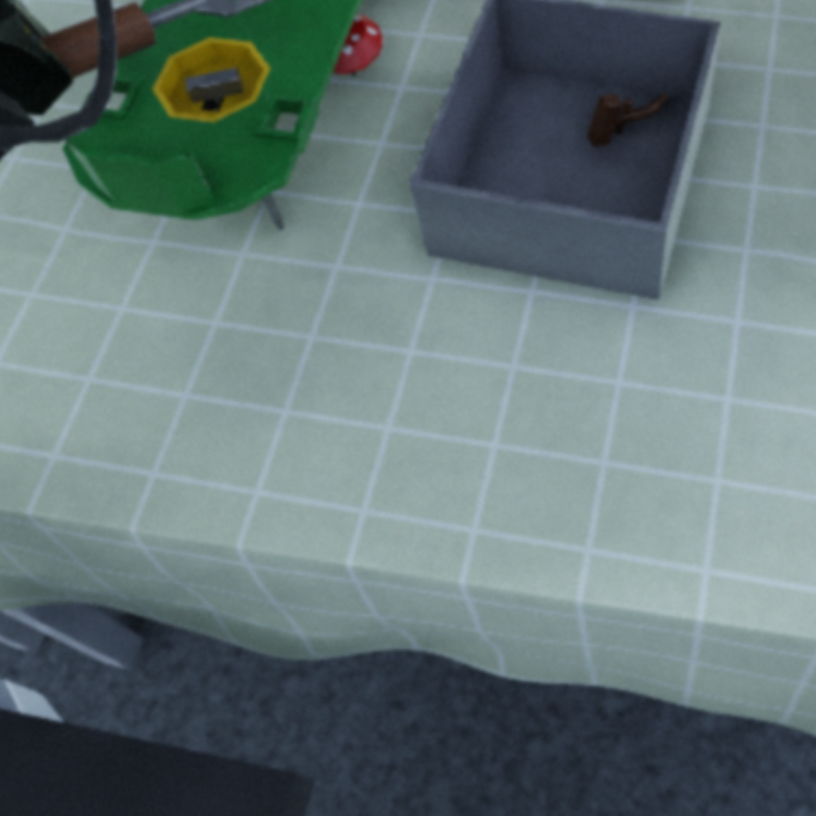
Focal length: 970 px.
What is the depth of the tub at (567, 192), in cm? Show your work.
Physical size ≈ 13.5 cm
Opposite edges: (533, 275), (586, 2)
Size in the image = √((586 − 533)² + (275 − 2)²) = 278 px
Depth = focal length × physical size ÷ size in the image = 970 × 13.5 ÷ 278 = 47.1 cm
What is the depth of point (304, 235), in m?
0.470
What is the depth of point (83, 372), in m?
0.441
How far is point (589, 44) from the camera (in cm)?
47.6
